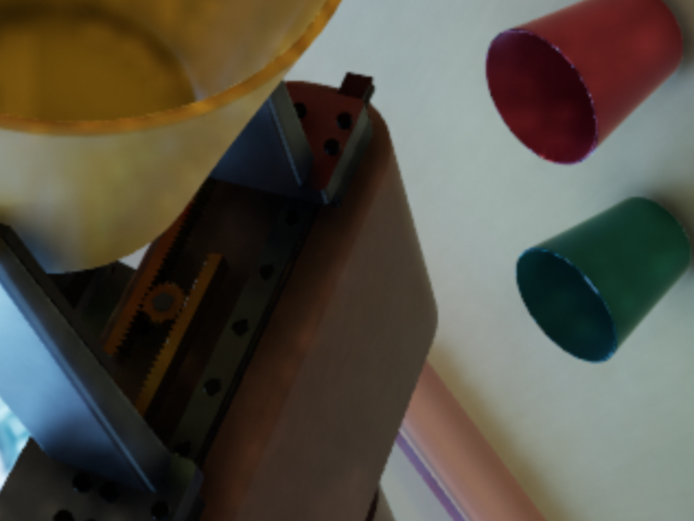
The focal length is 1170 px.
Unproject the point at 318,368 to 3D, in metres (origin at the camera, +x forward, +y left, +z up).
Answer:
(0.276, 0.007, -0.025)

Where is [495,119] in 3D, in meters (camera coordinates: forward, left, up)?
(0.764, -0.097, 0.092)

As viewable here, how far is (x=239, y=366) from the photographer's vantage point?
10.25 inches

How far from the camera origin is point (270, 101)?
0.244 m

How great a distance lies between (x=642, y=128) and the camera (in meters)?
0.656

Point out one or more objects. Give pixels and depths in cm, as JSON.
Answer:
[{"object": "teal plastic cup", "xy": [583, 263], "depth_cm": 63.7}]

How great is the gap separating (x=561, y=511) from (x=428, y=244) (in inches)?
10.09

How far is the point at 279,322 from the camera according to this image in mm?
269

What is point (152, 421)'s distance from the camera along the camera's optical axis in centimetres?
26.0

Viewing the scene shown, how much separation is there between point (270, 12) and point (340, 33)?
694 millimetres

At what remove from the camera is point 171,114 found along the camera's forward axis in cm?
13.4

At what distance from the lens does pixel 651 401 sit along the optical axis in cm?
79.8

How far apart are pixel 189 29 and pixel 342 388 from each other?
11.6 cm

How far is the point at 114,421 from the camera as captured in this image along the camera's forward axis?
8.43 inches
